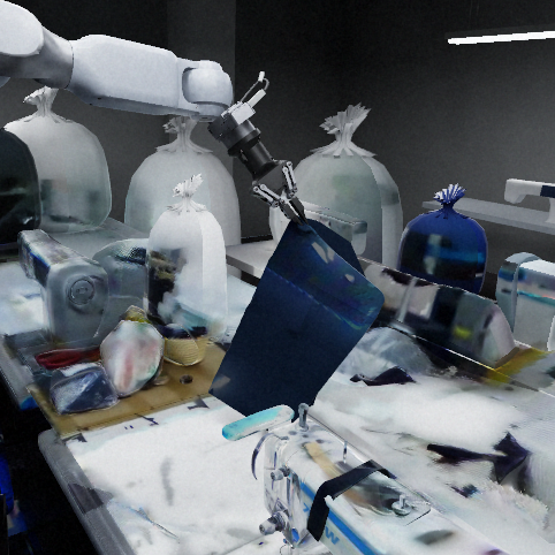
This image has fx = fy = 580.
Range to the white bag near (180, 244)? (Unit: meters)

about 1.56 metres

Guess how far pixel (347, 431) is from the lens. (Unit: meters)

about 1.18 metres

How far is pixel (136, 401) from where the picture was taken? (Unit: meters)

about 1.25 metres

Not the pixel distance, the real one: how far is the white bag near (180, 244) from pixel (347, 431)? (Unit: meters)

about 0.68 metres

i need the depth for pixel (304, 346)
(Unit: meters)

about 1.08 metres

For this image, determine the depth of pixel (21, 195). (Unit: meters)

about 2.46 metres

How much further from the lens than pixel (501, 457) is pixel (435, 350)? (Unit: meters)

about 0.53 metres

What distance is pixel (431, 357) from the camera at? (Unit: meters)

about 1.58 metres

